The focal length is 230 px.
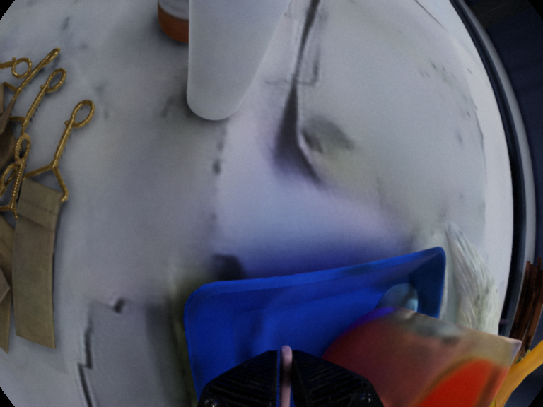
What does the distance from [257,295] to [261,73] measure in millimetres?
145

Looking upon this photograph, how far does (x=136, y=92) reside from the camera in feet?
0.37

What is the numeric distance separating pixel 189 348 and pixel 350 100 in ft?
0.68

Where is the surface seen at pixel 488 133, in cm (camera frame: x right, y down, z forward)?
(47.1, -15.3, 31.2)

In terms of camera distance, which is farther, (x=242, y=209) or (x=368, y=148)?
(x=368, y=148)

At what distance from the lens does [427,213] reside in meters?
0.20

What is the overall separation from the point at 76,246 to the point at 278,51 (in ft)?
0.65

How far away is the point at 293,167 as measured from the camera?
0.484ft

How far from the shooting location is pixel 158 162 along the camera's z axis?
0.12 meters

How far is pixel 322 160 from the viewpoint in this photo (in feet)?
0.51

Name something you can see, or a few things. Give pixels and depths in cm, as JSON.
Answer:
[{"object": "tan strap", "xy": [34, 196], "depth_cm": 7.8}, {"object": "pink stick", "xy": [285, 377], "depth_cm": 8.6}]

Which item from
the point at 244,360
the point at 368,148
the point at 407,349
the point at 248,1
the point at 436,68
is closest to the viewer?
the point at 248,1

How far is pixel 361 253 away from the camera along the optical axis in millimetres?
164

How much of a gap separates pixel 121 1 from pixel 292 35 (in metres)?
0.16

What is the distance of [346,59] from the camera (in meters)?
0.18

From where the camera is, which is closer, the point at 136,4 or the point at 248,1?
the point at 248,1

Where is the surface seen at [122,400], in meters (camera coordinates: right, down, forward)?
(-0.107, 0.142, 0.092)

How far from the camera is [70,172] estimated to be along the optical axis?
0.10m
